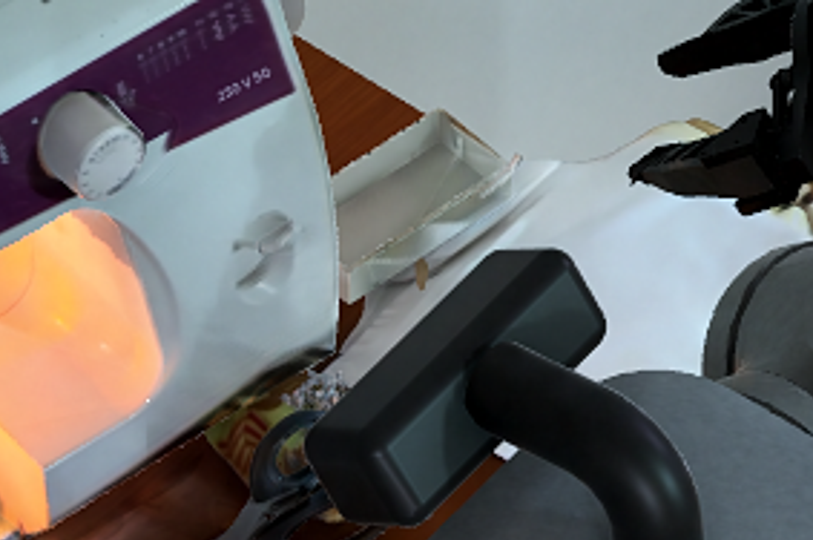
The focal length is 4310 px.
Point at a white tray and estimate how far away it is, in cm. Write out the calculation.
Location: (443, 193)
Edges: (378, 146), (442, 243)
Size in the image = √((442 - 378)² + (243 - 146)²) = 116 px
True size ≈ 6.6 cm
Depth = focal length × true size / size in the image = 4310 × 6.6 / 116 = 245.2 cm
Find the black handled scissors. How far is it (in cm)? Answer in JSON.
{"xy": [291, 489], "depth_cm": 222.1}
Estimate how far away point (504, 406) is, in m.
1.552
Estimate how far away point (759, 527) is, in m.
1.588
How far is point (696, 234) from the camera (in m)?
2.293
